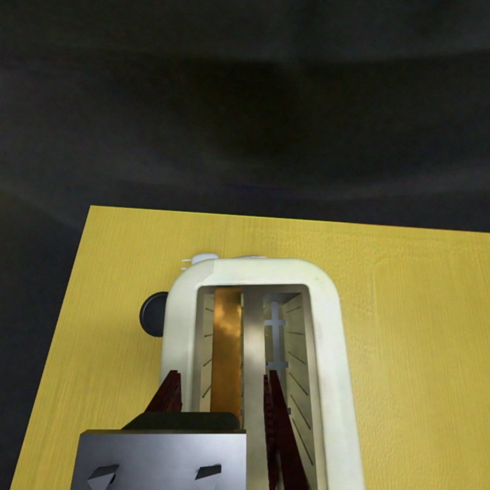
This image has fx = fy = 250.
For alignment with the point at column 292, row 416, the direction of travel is right.
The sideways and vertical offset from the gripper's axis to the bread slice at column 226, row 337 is 0 mm to the right and 21 mm up.
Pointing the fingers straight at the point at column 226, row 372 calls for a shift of 1 mm to the right and 4 mm up.
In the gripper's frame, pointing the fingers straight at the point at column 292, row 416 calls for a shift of 54 mm to the right and 95 mm down.
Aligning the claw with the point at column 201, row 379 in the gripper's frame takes 18 mm to the left and 16 mm down.
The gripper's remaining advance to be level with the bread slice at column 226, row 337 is 17 mm.
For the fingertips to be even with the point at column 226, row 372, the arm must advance 9 mm.
